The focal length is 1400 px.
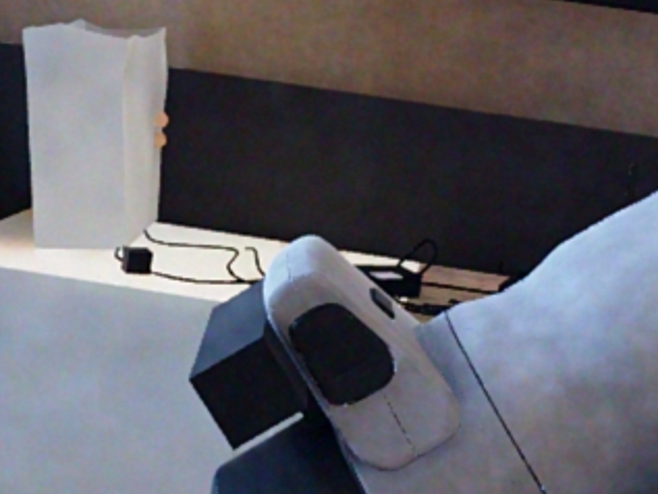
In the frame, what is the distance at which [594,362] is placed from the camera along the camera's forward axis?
1.365ft

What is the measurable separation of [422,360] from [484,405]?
0.023 meters

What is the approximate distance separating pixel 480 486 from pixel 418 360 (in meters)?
0.042

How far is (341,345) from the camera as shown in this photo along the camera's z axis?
1.377 feet

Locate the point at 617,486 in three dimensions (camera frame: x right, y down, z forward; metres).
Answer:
(0.088, 0.073, 0.426)

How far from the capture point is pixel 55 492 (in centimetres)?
169.5

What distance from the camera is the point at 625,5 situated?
1.906 metres

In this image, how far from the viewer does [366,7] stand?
2022 millimetres

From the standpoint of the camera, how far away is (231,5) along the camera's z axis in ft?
6.717

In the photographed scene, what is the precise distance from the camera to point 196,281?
169.2cm

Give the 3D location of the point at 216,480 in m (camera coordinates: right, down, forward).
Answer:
(-0.036, 0.075, 0.454)

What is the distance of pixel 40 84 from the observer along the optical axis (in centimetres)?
172.4

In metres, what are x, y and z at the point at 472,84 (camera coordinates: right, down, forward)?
(0.208, -0.236, 2.021)

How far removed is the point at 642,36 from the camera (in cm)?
197.8
